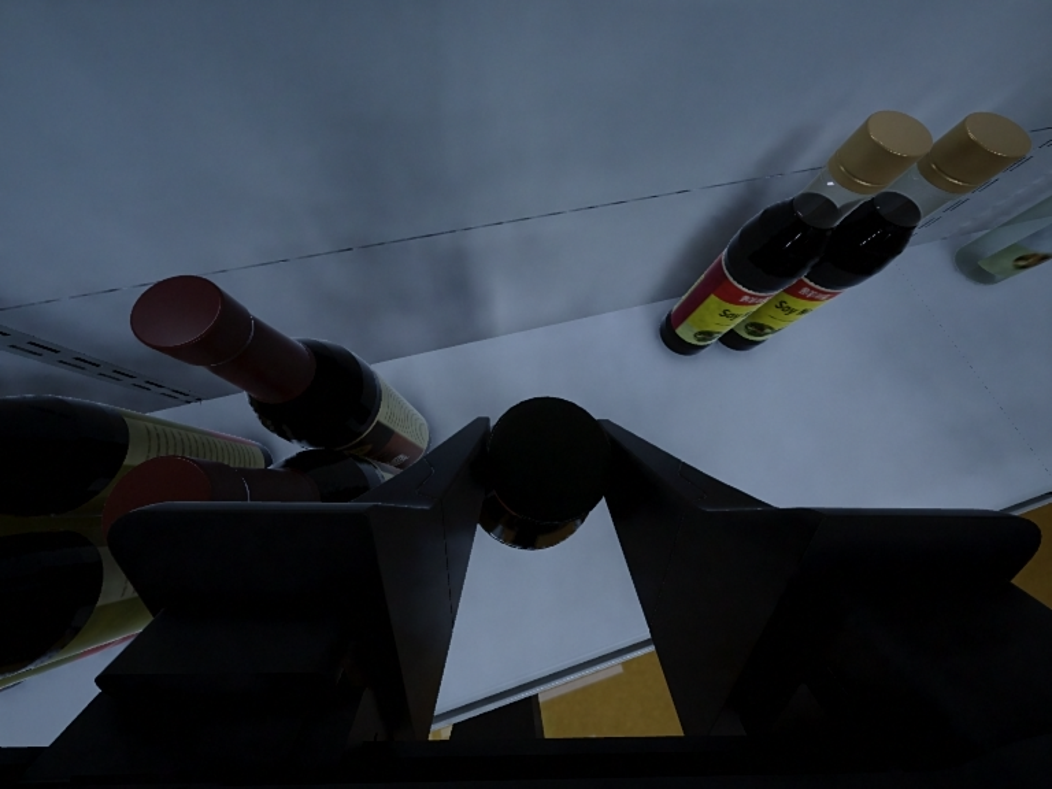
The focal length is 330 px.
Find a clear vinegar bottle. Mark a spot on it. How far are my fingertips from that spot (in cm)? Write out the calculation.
Where the fingertips would meet: at (536, 433), depth ≈ 11.1 cm
Clear vinegar bottle: at (1004, 240), depth ≈ 41.6 cm
Forward = object depth − fingertip depth = 41.6 − 11.1 = 30.5 cm
Right of the fingertips ≈ 60.3 cm
Down from the fingertips ≈ -20.8 cm
Distance = √(forward² + right² + down²) = √(30.5² + 60.3² + (-20.8)²) = 70.7 cm
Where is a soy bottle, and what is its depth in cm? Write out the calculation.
Position in the image: (725, 285)
Opposite edges: (739, 228), (784, 288)
Size in pixels = √((784 − 739)² + (288 − 228)²) = 75 px
Real size ≈ 6.0 cm
Distance from the camera = focal length × real size / size in pixels = 330 × 6.0 / 75 = 26.4 cm
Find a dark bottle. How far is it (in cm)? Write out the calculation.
Position in the image: (310, 381)
Opposite edges: (259, 421), (301, 337)
Size in pixels = √((301 − 259)² + (421 − 337)²) = 94 px
Real size ≈ 5.3 cm
Distance from the camera = focal length × real size / size in pixels = 330 × 5.3 / 94 = 18.6 cm
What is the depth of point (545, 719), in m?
1.202
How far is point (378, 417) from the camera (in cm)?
22.1
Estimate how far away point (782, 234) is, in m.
0.236
